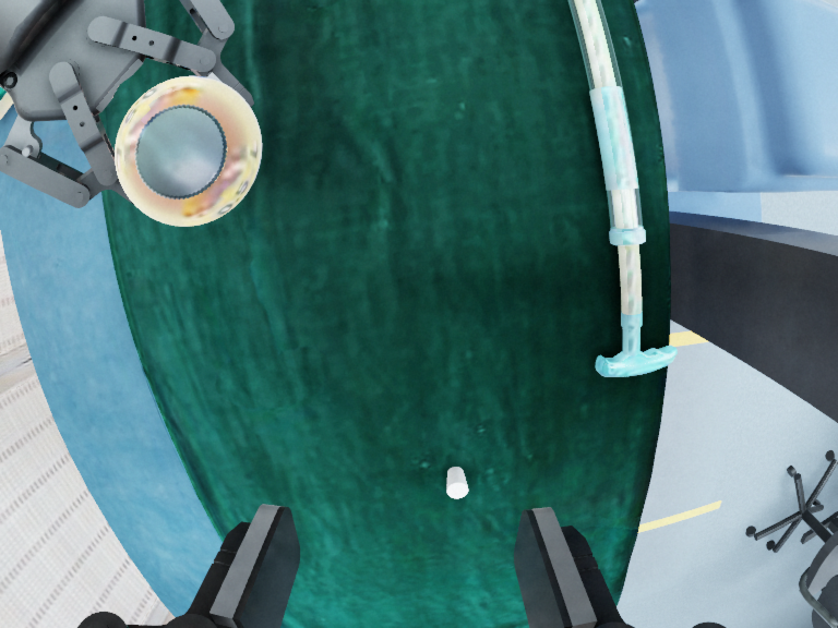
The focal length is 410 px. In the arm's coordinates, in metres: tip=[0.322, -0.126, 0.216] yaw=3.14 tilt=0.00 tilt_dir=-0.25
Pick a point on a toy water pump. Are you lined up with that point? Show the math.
Toy water pump: at (619, 130)
Where the gripper would land: (416, 304)
Offset right in the image: about 0.150 m
Offset up in the image: about 0.140 m
Image right, in the arm's axes = (cos(yaw), sin(yaw)) = (cos(3.14), sin(3.14)) = (-1.000, 0.002)
Image up, in the arm's axes = (-sin(yaw), cos(yaw)) = (-0.002, -1.000)
Move = offset right * image right + offset up * image up = 0.150 * (-1.000, 0.002) + 0.140 * (-0.002, -1.000) = (-0.150, -0.140) m
Goal = tip + move = (0.322, -0.126) + (-0.150, -0.140) = (0.172, -0.266) m
Distance to move = sqrt((-0.150)^2 + (-0.140)^2) = 0.205 m
Lined up (within 0.02 m)? 0.205 >= 0.02, so no
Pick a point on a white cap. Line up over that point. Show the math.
White cap: at (455, 474)
Where the gripper would land: (416, 304)
Offset right in the image: about 0.035 m
Offset up in the image: about -0.155 m
Image right, in the arm's axes = (cos(yaw), sin(yaw)) = (cos(3.14), sin(3.14)) = (-1.000, 0.002)
Image up, in the arm's axes = (-sin(yaw), cos(yaw)) = (-0.002, -1.000)
Move = offset right * image right + offset up * image up = 0.035 * (-1.000, 0.002) + (-0.155) * (-0.002, -1.000) = (-0.035, 0.155) m
Goal = tip + move = (0.322, -0.126) + (-0.035, 0.155) = (0.287, 0.029) m
Distance to move = sqrt((-0.035)^2 + 0.155^2) = 0.159 m
Already lined up (within 0.02 m)? 0.159 >= 0.02, so no
